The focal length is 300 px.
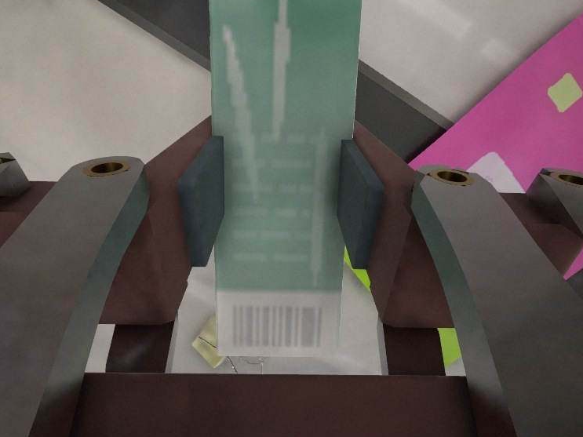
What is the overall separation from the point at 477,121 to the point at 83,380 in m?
0.20

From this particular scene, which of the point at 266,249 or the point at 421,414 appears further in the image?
the point at 266,249

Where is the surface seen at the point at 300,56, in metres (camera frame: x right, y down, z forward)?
(0.002, -0.041, 0.075)

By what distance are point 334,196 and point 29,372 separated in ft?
0.24

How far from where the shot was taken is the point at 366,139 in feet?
0.25

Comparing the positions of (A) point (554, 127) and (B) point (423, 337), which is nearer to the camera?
(B) point (423, 337)

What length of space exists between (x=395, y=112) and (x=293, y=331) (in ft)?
0.47

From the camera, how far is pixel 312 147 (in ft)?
0.26

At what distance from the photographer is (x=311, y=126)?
0.256 ft

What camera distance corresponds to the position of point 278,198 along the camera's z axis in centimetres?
8.1

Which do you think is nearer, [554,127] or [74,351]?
[74,351]

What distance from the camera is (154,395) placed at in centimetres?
2.0

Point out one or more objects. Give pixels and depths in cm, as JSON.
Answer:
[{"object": "green white tablet box", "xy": [299, 96], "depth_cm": 7.6}]

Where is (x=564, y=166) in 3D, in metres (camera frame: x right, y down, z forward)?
(0.161, -0.031, 0.178)

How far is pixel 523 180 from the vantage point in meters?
0.18

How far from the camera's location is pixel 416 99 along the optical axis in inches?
6.94

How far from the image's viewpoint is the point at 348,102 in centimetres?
7.7

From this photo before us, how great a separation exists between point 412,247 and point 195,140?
2.12 inches
